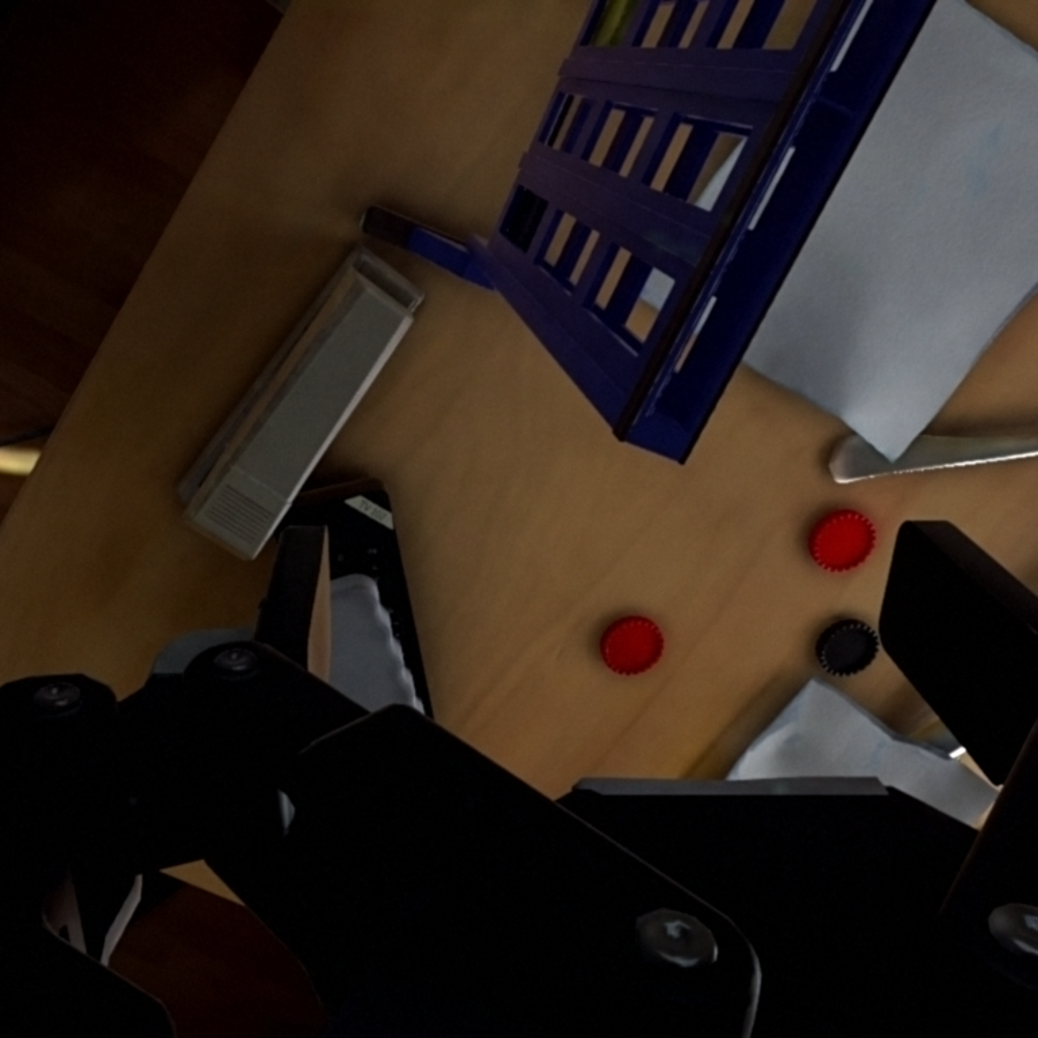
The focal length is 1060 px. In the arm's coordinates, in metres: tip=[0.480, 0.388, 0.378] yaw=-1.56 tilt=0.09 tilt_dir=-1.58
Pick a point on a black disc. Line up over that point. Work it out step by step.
Black disc: pixel (846, 658)
Going straight down, the gripper lands at: (409, 239)
Error right in the image ~ 0.233 m
Error up in the image ~ -0.223 m
Image right, in the arm's axes = (cos(yaw), sin(yaw)) = (cos(-1.56), sin(-1.56)) = (0.011, -1.000)
Image up, in the arm's axes = (-sin(yaw), cos(yaw)) = (1.000, 0.011)
Move = error right * image right + error up * image up = 0.233 * (0.011, -1.000) + (-0.223) * (1.000, 0.011) = (-0.220, -0.235) m
New position = tip + move = (0.480, 0.388) + (-0.220, -0.235) = (0.260, 0.153) m
Length of the move = sqrt((-0.220)**2 + (-0.235)**2) = 0.322 m
Already lined up (within 0.02 m)? 0.322 >= 0.02, so no
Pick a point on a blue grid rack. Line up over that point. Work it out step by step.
Blue grid rack: pixel (721, 238)
Going straight down, the gripper lands at: (409, 239)
Error right in the image ~ 0.039 m
Error up in the image ~ 0.039 m
Image right, in the arm's axes = (cos(yaw), sin(yaw)) = (cos(-1.56), sin(-1.56)) = (0.011, -1.000)
Image up, in the arm's axes = (-sin(yaw), cos(yaw)) = (1.000, 0.011)
Move = error right * image right + error up * image up = 0.039 * (0.011, -1.000) + 0.039 * (1.000, 0.011) = (0.039, -0.039) m
New position = tip + move = (0.480, 0.388) + (0.039, -0.039) = (0.519, 0.349) m
Length of the move = sqrt(0.039**2 + (-0.039)**2) = 0.055 m
Already lined up (within 0.02 m)? 0.055 >= 0.02, so no
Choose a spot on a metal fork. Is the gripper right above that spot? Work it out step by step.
Metal fork: pixel (867, 462)
Going straight down, the gripper lands at: (409, 239)
Error right in the image ~ 0.225 m
Error up in the image ~ -0.112 m
Image right, in the arm's axes = (cos(yaw), sin(yaw)) = (cos(-1.56), sin(-1.56)) = (0.011, -1.000)
Image up, in the arm's axes = (-sin(yaw), cos(yaw)) = (1.000, 0.011)
Move = error right * image right + error up * image up = 0.225 * (0.011, -1.000) + (-0.112) * (1.000, 0.011) = (-0.110, -0.226) m
New position = tip + move = (0.480, 0.388) + (-0.110, -0.226) = (0.370, 0.162) m
Length of the move = sqrt((-0.110)**2 + (-0.226)**2) = 0.251 m
Lined up (within 0.02 m)? 0.251 >= 0.02, so no
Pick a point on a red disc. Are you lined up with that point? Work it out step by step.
Red disc: pixel (619, 642)
Going straight down, the gripper lands at: (409, 239)
Error right in the image ~ 0.109 m
Error up in the image ~ -0.205 m
Image right, in the arm's axes = (cos(yaw), sin(yaw)) = (cos(-1.56), sin(-1.56)) = (0.011, -1.000)
Image up, in the arm's axes = (-sin(yaw), cos(yaw)) = (1.000, 0.011)
Move = error right * image right + error up * image up = 0.109 * (0.011, -1.000) + (-0.205) * (1.000, 0.011) = (-0.204, -0.111) m
New position = tip + move = (0.480, 0.388) + (-0.204, -0.111) = (0.276, 0.277) m
Length of the move = sqrt((-0.204)**2 + (-0.111)**2) = 0.232 m
Lined up (within 0.02 m)? 0.232 >= 0.02, so no
